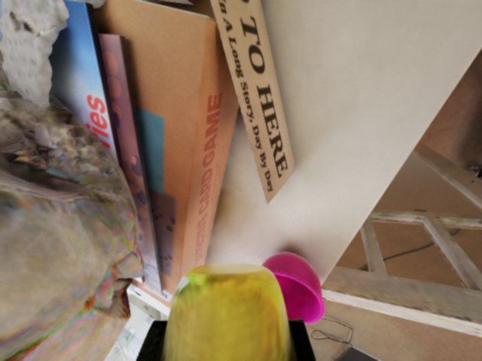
From the tips of the fingers, how far forward along the approach axis is the purple book at (117,63) in centimetres? Just the number.
4.0
Work out how far the gripper fingertips are from the bookmark at (239,16). [centimetres] Just the number.
14.8
What's the left-right and up-down distance between where the gripper is pointing and the purple book at (117,63) in centimetres? Just the number. Positive means right and down.
(-5.3, -12.1)
